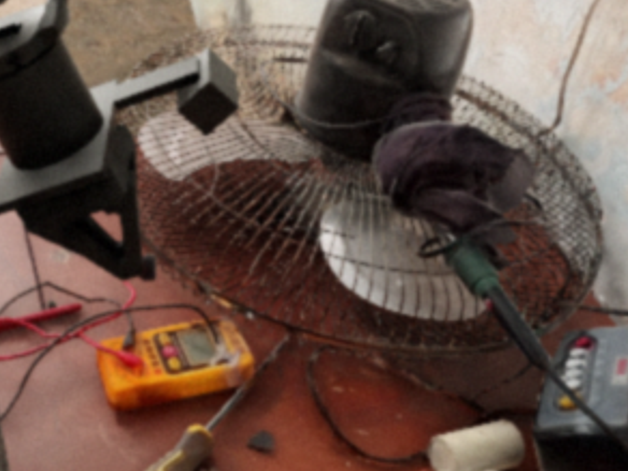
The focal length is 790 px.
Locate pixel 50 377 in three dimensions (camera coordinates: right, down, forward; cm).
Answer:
(-18.8, 10.1, 54.7)

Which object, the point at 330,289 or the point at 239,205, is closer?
the point at 330,289

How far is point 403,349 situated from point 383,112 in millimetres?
189

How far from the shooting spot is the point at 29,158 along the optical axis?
0.396m

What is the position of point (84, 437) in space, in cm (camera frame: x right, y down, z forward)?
(-15.3, 13.5, 51.7)

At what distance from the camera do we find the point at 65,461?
19.72 inches

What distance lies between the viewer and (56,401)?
53.3 centimetres

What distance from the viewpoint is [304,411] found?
1.900ft

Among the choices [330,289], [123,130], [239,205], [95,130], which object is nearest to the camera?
[95,130]

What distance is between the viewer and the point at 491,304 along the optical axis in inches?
20.88

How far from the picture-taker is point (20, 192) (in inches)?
15.21

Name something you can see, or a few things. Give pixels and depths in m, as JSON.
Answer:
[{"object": "orange multimeter", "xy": [164, 366], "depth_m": 0.547}, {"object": "wire cage fan", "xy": [373, 24], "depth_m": 0.605}, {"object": "dark purple cloth", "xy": [452, 198], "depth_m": 0.557}, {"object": "green handled soldering iron", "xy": [480, 276], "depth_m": 0.539}, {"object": "off-white cylinder", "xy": [502, 441], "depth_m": 0.562}]

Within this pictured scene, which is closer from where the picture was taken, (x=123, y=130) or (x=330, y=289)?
(x=123, y=130)

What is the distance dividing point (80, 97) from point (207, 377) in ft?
0.778

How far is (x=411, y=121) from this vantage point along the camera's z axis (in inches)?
23.95

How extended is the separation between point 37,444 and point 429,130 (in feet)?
1.120

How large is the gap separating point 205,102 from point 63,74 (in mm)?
74

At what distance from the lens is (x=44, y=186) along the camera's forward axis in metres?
0.384
